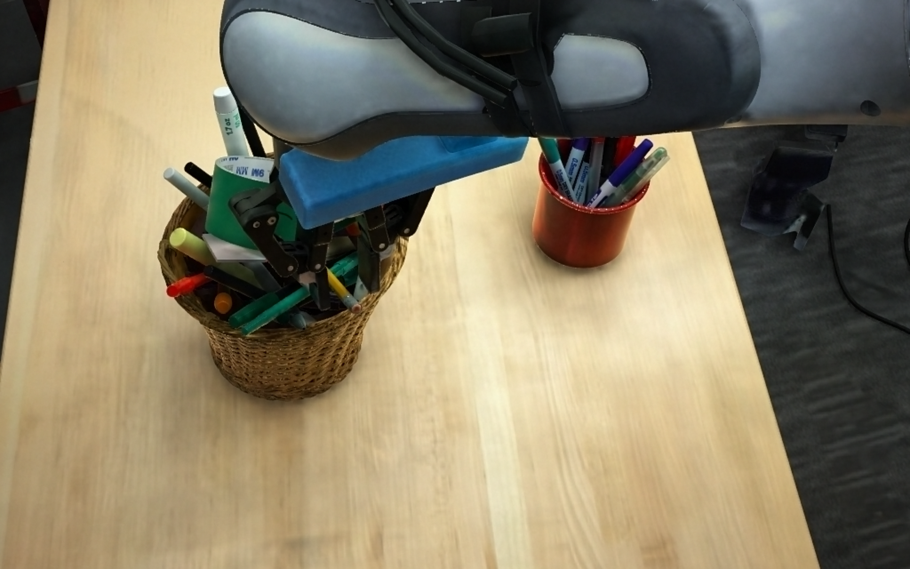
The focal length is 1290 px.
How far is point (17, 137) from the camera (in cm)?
247.1
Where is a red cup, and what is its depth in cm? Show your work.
Pixel: (578, 235)
Endpoints: (535, 204), (629, 228)
Size in the image = sqrt((629 - 535)^2 + (228 - 204)^2) = 97 px
True size ≈ 7.9 cm
Distance from the camera = focal length * true size / size in the image = 1290 * 7.9 / 97 = 105.1 cm
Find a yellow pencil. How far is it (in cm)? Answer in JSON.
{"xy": [341, 292], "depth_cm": 86.6}
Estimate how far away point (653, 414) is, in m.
1.00
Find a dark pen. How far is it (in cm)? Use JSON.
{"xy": [217, 275], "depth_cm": 86.5}
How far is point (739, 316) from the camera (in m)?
1.07
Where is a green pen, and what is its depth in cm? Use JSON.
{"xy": [301, 292], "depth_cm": 87.8}
